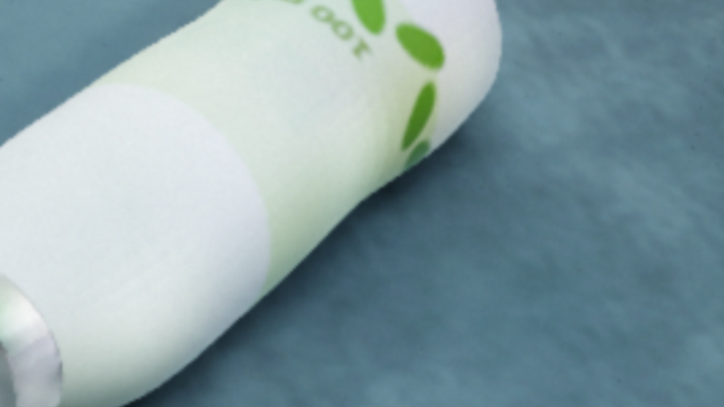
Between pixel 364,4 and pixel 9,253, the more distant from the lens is pixel 364,4.
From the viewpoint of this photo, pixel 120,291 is 28.4 centimeters away.
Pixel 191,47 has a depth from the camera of 31.8 centimeters.
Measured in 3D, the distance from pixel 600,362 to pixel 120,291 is 8.4 centimeters.
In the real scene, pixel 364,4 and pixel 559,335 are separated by 5.6 centimeters, point to point.
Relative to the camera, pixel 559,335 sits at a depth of 34.0 centimeters.
